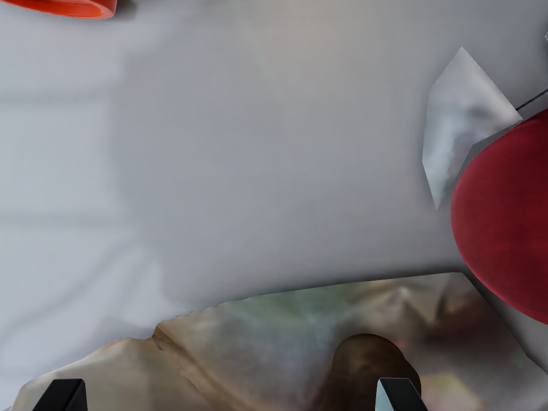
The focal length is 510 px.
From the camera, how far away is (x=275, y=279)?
246mm

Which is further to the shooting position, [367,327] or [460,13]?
[367,327]

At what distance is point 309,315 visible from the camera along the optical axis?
240 mm

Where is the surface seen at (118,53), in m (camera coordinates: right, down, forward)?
(-0.069, -0.067, 0.222)

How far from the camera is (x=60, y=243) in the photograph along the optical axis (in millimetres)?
251

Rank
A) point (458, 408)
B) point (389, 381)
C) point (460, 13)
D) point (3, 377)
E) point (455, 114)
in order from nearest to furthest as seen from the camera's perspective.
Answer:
1. point (389, 381)
2. point (455, 114)
3. point (460, 13)
4. point (458, 408)
5. point (3, 377)

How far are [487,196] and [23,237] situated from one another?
8.47 inches

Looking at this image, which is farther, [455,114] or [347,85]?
[347,85]

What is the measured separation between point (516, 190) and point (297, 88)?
0.328 feet

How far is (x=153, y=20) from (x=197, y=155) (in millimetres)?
61

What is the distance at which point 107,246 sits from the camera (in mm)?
249

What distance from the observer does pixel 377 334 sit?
24.0 centimetres

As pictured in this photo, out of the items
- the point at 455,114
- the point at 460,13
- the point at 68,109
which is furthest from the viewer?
the point at 68,109

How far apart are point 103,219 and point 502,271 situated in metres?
0.176

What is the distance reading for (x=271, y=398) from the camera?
254 millimetres

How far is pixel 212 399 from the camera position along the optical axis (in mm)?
261

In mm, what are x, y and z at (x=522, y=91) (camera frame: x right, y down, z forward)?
(101, -46, 213)

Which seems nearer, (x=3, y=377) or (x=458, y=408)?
(x=458, y=408)

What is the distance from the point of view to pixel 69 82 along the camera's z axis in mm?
228

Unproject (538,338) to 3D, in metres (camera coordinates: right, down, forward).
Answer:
(0.123, 0.062, 0.242)

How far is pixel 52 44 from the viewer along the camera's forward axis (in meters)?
0.224

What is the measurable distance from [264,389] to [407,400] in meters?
0.158
